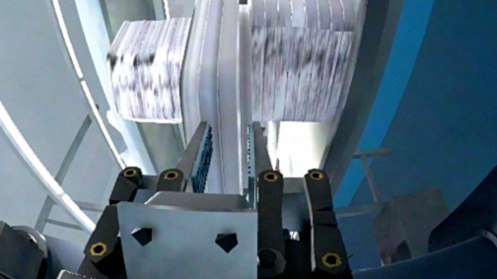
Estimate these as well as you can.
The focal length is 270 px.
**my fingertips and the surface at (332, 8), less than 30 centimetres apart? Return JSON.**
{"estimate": true}

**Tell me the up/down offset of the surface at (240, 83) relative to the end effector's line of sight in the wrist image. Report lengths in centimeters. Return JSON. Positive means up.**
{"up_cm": 1.2}

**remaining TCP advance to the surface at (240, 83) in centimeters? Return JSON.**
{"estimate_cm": 9.0}

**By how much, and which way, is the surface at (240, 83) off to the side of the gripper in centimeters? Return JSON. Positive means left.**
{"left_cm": -0.5}

